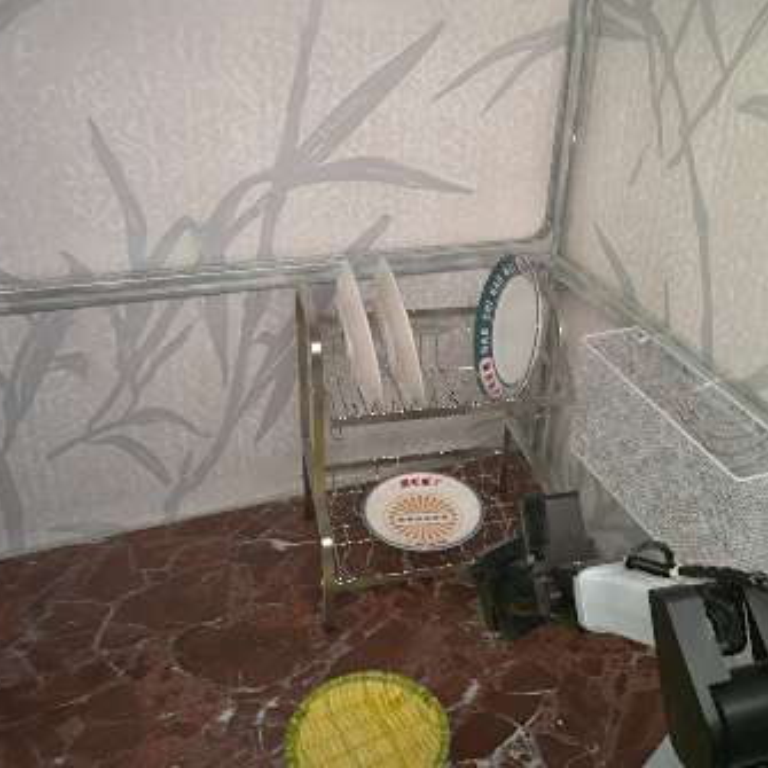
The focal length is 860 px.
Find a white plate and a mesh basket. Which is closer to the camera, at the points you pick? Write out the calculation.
White plate: pixel (500, 312), depth ≈ 119.5 cm
Mesh basket: pixel (659, 537), depth ≈ 104.3 cm
Compare the depths: 104.3 < 119.5
Closer: mesh basket
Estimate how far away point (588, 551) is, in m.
0.882
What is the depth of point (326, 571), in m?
1.075
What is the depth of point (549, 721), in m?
1.037
